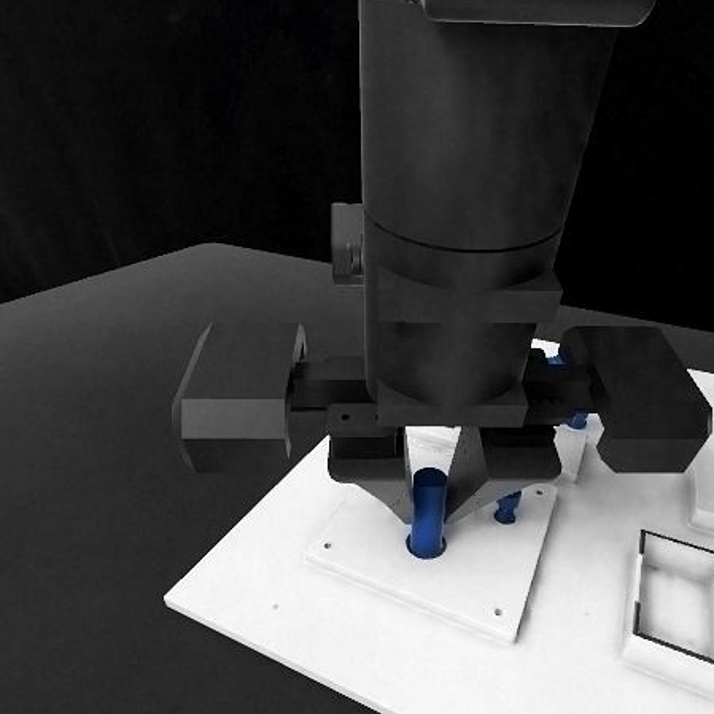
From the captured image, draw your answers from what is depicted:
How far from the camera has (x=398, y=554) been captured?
0.797ft

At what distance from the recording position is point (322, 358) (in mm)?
474

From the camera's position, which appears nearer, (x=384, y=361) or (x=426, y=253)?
(x=426, y=253)

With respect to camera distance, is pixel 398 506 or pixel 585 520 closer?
pixel 398 506

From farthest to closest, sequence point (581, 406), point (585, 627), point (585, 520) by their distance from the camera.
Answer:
point (585, 520) > point (585, 627) > point (581, 406)

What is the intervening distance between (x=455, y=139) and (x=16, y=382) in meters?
0.454

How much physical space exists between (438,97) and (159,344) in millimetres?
449

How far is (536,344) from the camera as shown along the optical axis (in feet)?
1.575

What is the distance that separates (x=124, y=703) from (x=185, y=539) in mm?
89

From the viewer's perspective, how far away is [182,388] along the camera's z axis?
0.176 meters

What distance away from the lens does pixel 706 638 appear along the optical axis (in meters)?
0.201

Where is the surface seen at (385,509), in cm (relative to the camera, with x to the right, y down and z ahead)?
(1.7, 8.7, 27.2)

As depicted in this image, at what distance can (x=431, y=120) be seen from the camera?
0.366 ft

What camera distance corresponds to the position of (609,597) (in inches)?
8.78

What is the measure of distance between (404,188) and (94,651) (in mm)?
234

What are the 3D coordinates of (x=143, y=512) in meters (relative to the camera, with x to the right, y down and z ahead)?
(-0.125, 0.095, 0.297)

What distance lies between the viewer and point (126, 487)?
1.042 feet

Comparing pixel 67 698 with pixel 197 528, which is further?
pixel 197 528

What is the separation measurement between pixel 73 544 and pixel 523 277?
275mm

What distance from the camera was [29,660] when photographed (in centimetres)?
21.5

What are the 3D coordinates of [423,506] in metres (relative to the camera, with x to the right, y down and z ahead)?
(0.032, 0.072, 0.229)

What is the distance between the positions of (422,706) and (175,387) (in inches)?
12.74

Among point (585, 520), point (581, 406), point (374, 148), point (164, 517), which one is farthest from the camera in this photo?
point (164, 517)
